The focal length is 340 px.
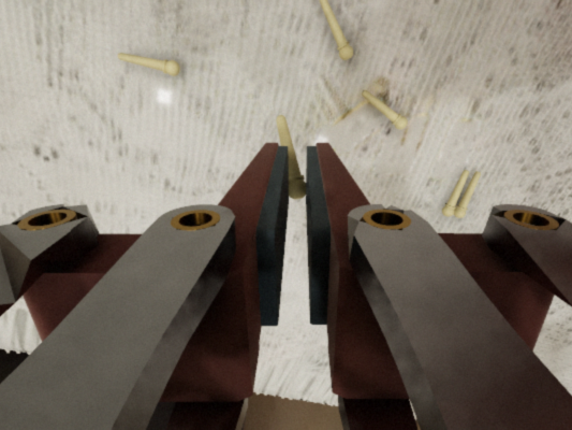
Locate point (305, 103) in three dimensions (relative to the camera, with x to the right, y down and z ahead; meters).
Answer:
(0.011, -0.060, 0.181)

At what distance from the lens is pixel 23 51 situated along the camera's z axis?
0.173m

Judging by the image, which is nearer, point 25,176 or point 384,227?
point 384,227

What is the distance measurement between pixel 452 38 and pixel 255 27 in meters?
0.098

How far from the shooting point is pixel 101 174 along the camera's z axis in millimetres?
203

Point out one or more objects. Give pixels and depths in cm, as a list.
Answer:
- cream bridge pin (167, 67): 16.8 cm

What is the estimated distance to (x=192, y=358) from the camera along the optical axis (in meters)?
0.046

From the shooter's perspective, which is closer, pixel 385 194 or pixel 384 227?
pixel 384 227

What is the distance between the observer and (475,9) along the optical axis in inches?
6.26

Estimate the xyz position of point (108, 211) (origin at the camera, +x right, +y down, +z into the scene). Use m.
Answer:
(-0.108, -0.002, 0.214)

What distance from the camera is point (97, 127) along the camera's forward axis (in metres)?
0.190

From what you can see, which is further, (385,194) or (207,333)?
(385,194)

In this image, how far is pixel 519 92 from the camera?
176 millimetres

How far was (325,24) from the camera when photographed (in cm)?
16.4

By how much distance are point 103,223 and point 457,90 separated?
0.727 ft

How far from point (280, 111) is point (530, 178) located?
156 millimetres

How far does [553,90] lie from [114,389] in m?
0.232

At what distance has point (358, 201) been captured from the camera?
2.40 inches
